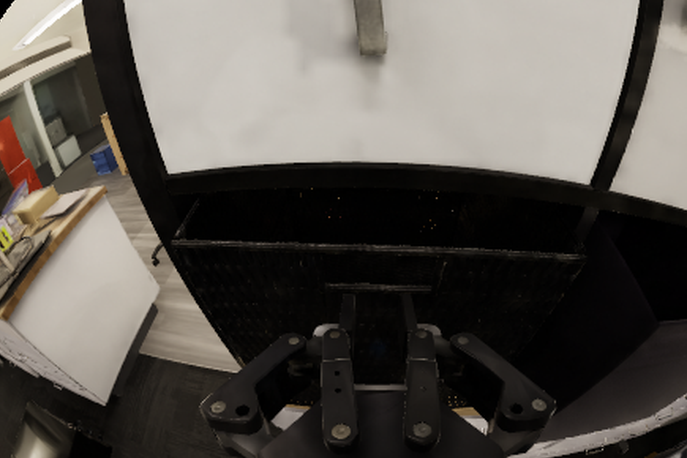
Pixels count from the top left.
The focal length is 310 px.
claw alignment to pixel (542, 105) (centimeters; positive means right and up) ... 10.4, 12.8
fingertips to pixel (123, 149) (centimeters) ... 23.2
pixel (542, 105) forward distance from tips along the approach axis (centimeters) ... 2.5
